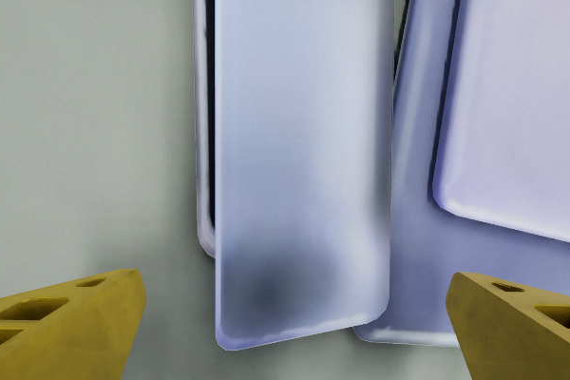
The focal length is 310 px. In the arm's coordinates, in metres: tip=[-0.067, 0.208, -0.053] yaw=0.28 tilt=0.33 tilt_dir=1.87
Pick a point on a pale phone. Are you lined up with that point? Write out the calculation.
Pale phone: at (306, 55)
Going straight down, the gripper lands at: (293, 252)
Error right in the image ≈ 0.005 m
Error up in the image ≈ 0.074 m
Image right, in the arm's axes = (cos(yaw), sin(yaw)) = (cos(0.28), sin(0.28)) = (0.961, 0.276)
Image up, in the arm's axes = (-sin(yaw), cos(yaw)) = (-0.276, 0.961)
Move = error right × image right + error up × image up = 0.005 × (0.961, 0.276) + 0.074 × (-0.276, 0.961) = (-0.016, 0.072) m
New position = tip + move = (-0.067, 0.208) + (-0.016, 0.072) = (-0.083, 0.280) m
Length of the move = √((-0.016)² + 0.072²) = 0.074 m
Lined up (within 0.02 m)? 0.074 ≥ 0.02, so no
